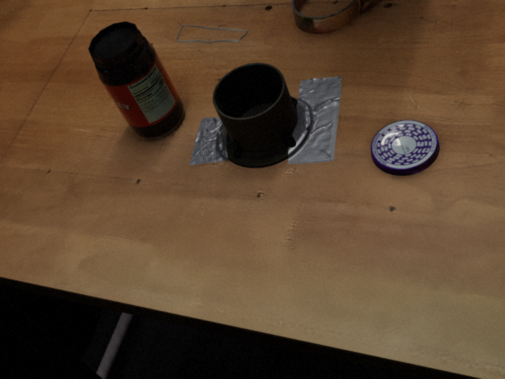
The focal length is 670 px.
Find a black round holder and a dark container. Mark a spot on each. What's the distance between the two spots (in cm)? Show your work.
Black round holder: pixel (250, 112), depth ~ 78.0 cm
Dark container: pixel (131, 60), depth ~ 72.6 cm
Offset in the image plane ~ 14.2 cm
Depth offset = 78.0 - 72.6 = 5.4 cm
Distance = sqrt(offset in the image plane**2 + depth offset**2) = sqrt(14.2**2 + 5.4**2) = 15.2 cm
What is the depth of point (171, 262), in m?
0.69
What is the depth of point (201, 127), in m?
0.80
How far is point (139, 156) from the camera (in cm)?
80.2
